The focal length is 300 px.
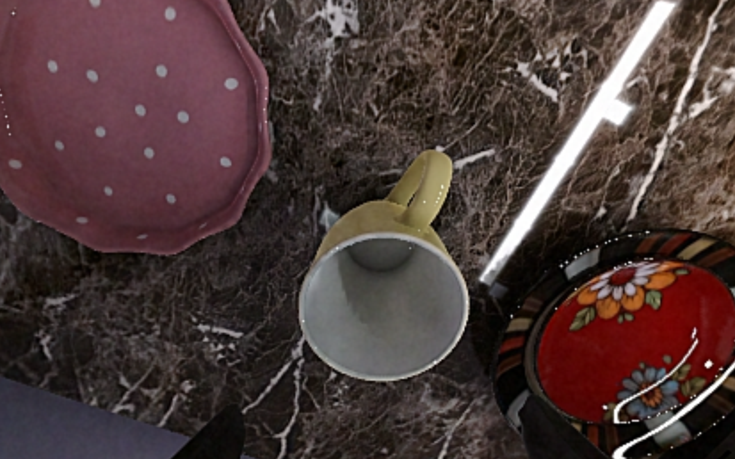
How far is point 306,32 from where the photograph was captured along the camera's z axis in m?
0.194

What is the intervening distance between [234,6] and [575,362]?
1.238 ft

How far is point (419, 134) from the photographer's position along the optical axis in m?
0.214

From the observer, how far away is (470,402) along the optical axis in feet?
0.971

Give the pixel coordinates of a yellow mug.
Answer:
[397, 301]

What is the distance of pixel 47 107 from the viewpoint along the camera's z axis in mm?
206

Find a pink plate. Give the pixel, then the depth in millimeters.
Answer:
(178,137), 210 millimeters

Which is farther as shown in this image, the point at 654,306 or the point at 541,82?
the point at 654,306

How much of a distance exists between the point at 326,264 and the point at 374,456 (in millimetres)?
246

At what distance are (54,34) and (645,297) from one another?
459 mm

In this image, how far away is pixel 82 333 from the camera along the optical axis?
27.9 cm

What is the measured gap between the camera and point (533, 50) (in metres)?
0.193

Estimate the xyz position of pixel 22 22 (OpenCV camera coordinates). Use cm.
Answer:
(-21.6, -13.1, 19.0)

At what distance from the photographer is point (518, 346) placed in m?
0.248

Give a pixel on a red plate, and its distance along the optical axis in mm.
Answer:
(664, 328), 244 mm

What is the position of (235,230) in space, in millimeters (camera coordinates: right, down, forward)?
(-103, 0, 243)

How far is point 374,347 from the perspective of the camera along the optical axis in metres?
0.175

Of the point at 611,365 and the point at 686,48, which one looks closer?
the point at 686,48

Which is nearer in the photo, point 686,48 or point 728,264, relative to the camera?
point 686,48

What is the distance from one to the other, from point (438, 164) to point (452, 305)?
73mm
